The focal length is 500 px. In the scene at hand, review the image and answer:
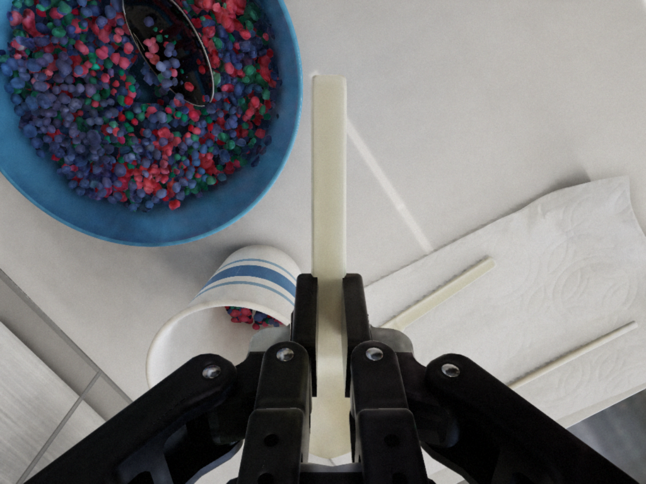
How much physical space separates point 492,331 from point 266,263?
0.179 meters

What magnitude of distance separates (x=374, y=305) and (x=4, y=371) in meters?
0.261

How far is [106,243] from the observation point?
352 millimetres

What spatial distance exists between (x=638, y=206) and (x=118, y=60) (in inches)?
13.52

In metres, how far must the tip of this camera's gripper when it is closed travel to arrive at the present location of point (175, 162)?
0.180

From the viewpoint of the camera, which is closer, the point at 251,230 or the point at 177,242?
the point at 177,242

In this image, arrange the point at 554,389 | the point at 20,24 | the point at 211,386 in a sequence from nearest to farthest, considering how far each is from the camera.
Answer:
the point at 211,386, the point at 20,24, the point at 554,389

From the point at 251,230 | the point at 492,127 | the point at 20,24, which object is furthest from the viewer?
the point at 251,230

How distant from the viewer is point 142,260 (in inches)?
14.04

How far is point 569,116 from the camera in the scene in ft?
1.052

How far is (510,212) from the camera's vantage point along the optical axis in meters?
0.343

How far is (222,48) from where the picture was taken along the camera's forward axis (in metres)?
0.271

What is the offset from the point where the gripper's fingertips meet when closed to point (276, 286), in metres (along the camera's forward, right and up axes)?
(0.110, -0.028, -0.007)

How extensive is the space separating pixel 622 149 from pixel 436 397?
0.282 metres

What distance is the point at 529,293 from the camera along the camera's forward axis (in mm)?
362

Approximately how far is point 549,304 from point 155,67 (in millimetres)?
307

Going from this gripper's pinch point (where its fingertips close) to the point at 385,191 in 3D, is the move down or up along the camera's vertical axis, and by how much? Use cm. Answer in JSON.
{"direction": "up", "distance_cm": 5.3}

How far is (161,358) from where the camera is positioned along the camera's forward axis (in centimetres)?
26.6

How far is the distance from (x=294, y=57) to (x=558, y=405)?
1.083 ft

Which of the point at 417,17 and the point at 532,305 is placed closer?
the point at 417,17

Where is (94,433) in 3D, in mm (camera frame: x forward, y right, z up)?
(108, -49, -41)

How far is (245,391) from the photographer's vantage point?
0.127 metres

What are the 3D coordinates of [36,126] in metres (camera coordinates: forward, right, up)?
(0.292, -0.166, 0.067)

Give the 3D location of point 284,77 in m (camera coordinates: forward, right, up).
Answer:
(0.271, -0.021, 0.089)

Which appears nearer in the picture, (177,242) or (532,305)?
(177,242)

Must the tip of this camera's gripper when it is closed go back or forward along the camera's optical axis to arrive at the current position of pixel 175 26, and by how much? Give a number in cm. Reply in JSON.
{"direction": "forward", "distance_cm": 9.3}

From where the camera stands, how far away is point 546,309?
0.366 meters
